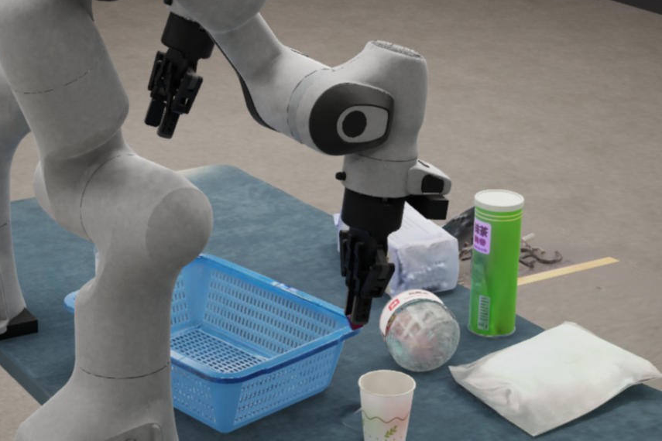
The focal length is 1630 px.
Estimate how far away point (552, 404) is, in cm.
207.6
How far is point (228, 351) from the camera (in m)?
2.251
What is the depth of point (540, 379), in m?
2.112
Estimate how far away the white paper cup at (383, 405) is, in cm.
199.6
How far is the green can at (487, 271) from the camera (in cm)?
230.3
